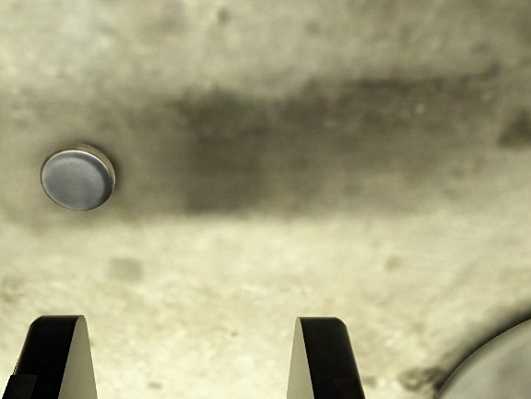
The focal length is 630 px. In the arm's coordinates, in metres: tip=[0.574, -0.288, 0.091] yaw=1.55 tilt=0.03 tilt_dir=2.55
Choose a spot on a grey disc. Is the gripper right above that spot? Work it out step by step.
Grey disc: at (84, 181)
Where the gripper would land: (191, 179)
Error right in the picture ≈ -0.022 m
Error up in the picture ≈ 0.002 m
Picture right, in the arm's axes = (cos(yaw), sin(yaw)) = (cos(1.55), sin(1.55)) = (0.021, 1.000)
Picture up, in the arm's axes = (-sin(yaw), cos(yaw)) = (-1.000, 0.021)
Move = error right × picture right + error up × picture up = -0.022 × (0.021, 1.000) + 0.002 × (-1.000, 0.021) = (-0.002, -0.022) m
Goal = tip + move = (0.574, -0.288) + (-0.002, -0.022) = (0.572, -0.310) m
Distance to move = √((-0.002)² + (-0.022)²) = 0.022 m
Lined up (within 0.02 m)? 0.022 ≥ 0.02, so no
